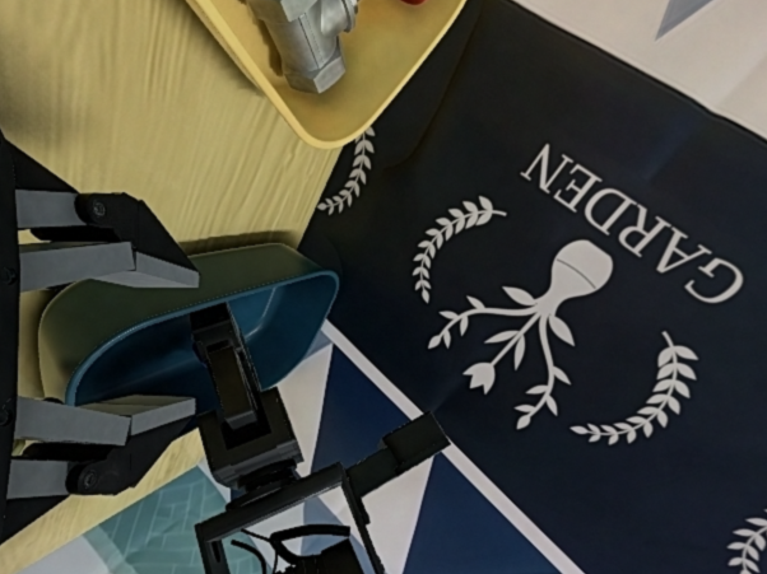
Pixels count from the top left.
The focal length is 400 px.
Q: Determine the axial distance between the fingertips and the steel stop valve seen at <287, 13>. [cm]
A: 4.0 centimeters
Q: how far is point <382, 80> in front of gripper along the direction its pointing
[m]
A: 0.102 meters
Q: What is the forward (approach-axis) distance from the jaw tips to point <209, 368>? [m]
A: 0.116 meters
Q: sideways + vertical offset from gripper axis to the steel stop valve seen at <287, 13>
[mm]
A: 37 millimeters right, 163 millimeters up
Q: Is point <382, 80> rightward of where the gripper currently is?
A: Yes
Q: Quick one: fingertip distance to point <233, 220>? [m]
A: 0.191 meters
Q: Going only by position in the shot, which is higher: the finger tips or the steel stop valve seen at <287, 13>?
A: The steel stop valve seen at <287, 13>
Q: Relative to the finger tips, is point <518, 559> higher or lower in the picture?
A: Lower
